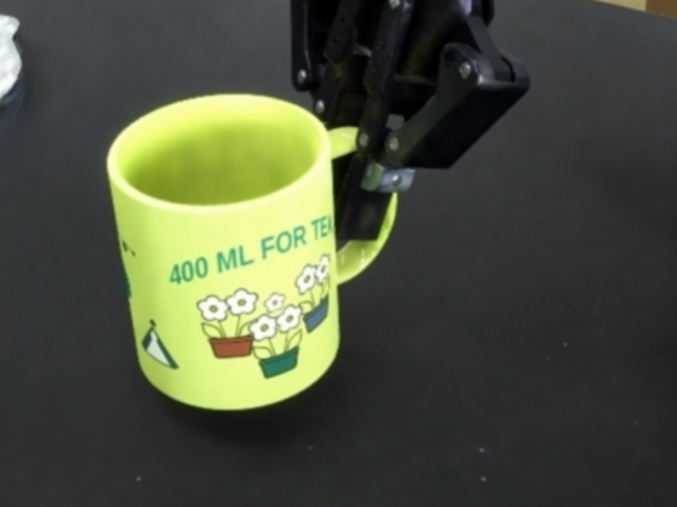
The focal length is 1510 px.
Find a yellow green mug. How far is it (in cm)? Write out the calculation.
Position in the image: (259, 272)
Opposite edges: (238, 94), (287, 398)
Size in pixels = sqrt((287 - 238)^2 + (398 - 94)^2) = 308 px
Actual size ≈ 12.3 cm
Depth = focal length * actual size / size in pixels = 1510 * 12.3 / 308 = 60.3 cm
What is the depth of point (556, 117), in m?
0.833
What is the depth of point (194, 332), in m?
0.572
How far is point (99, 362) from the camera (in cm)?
65.7
